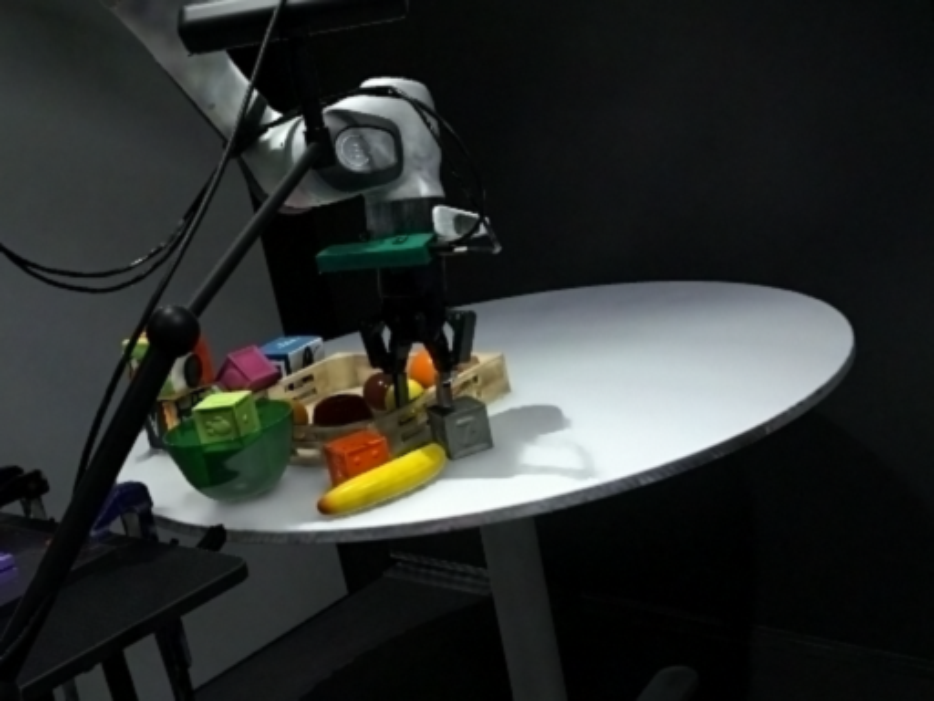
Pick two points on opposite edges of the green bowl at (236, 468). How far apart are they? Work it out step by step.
Physical span: about 13.1 cm
Edges: (178, 467), (291, 437)
Span in pixels = sqrt((291 - 178)^2 + (467 - 437)^2) = 117 px
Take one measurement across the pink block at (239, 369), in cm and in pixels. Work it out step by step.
Physical span: about 6.1 cm
Edges: (226, 356), (258, 388)
Span in pixels = sqrt((258 - 226)^2 + (388 - 356)^2) = 45 px
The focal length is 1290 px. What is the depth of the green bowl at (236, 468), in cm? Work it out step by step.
Distance from the camera = focal length * physical span / span in pixels = 1290 * 13.1 / 117 = 144.4 cm
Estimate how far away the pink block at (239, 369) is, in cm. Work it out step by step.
Distance from the camera = focal length * physical span / span in pixels = 1290 * 6.1 / 45 = 174.9 cm
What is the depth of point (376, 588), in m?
3.006
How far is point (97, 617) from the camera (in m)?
1.094
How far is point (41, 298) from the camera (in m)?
2.381
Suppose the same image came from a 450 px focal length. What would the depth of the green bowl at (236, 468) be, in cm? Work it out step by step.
Distance from the camera = focal length * physical span / span in pixels = 450 * 13.1 / 117 = 50.4 cm
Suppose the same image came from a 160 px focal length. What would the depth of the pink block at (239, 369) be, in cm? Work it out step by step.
Distance from the camera = focal length * physical span / span in pixels = 160 * 6.1 / 45 = 21.7 cm
